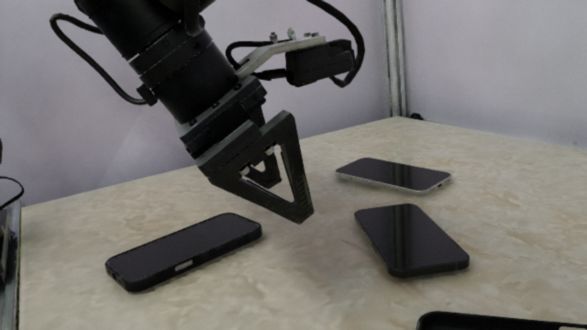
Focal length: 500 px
**need distance the black phone at (413, 237) to point (119, 38)**
Approximately 307 millimeters.

**Say which is more distant from the camera: the black phone at (413, 237) or point (119, 38).**
It's the black phone at (413, 237).

**Compute the depth of point (134, 236) in camera coordinates.**
Looks like 579 millimeters.

**What's the straight distance from point (385, 254) over to point (134, 236)?**
I'd say 301 millimeters.

**Estimate depth: point (305, 145).**
Roughly 883 millimeters.

**depth of point (455, 313)**
Close to 343 millimeters.

**What is the direct line distance between point (514, 187) and point (455, 313)?**
Close to 292 millimeters.

